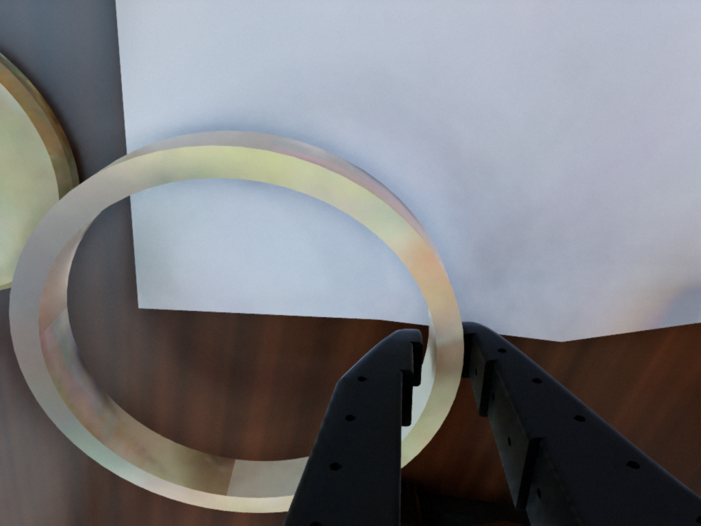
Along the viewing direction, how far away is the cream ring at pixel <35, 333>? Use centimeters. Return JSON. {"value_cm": 9.9}
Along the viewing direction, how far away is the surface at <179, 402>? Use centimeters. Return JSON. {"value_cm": 14.8}
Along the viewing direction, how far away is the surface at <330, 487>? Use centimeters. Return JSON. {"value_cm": 6.7}
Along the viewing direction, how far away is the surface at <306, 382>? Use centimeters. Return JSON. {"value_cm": 14.4}
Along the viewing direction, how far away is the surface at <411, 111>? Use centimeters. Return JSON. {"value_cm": 10.6}
